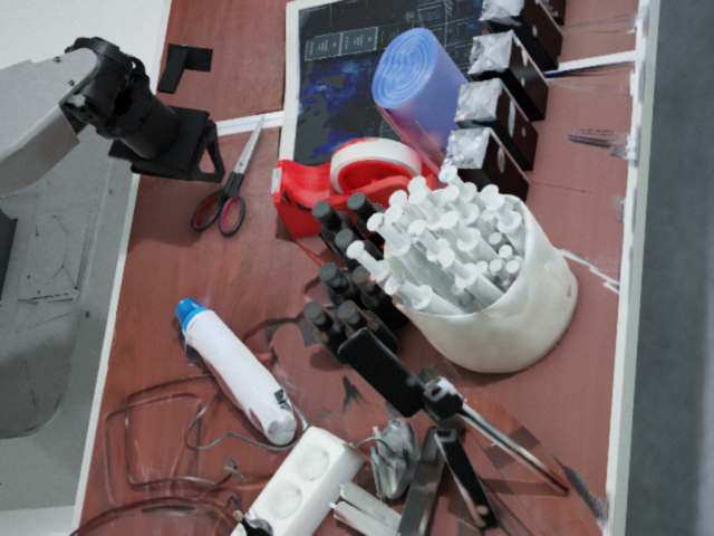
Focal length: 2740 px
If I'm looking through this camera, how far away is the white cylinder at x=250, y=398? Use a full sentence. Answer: The estimated depth of the white cylinder at x=250, y=398 from the camera is 2.72 meters.
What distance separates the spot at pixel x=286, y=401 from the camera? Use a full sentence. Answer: The camera sees the spot at pixel x=286, y=401 at a depth of 2.72 meters.
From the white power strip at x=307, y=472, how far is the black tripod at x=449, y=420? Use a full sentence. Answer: Between the white power strip at x=307, y=472 and the black tripod at x=449, y=420, the distance is 0.17 meters.
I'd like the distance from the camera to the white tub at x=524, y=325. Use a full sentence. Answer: The camera's distance to the white tub at x=524, y=325 comes out to 2.59 meters.
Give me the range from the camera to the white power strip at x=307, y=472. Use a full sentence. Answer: The camera depth at the white power strip at x=307, y=472 is 2.67 meters.
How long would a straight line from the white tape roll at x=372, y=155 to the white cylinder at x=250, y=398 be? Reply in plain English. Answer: Straight-line distance, the white tape roll at x=372, y=155 to the white cylinder at x=250, y=398: 0.27 meters.
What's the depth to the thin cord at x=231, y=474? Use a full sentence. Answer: In this image, the depth of the thin cord at x=231, y=474 is roughly 2.70 meters.
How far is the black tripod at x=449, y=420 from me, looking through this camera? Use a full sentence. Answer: The black tripod at x=449, y=420 is at a depth of 2.58 meters.
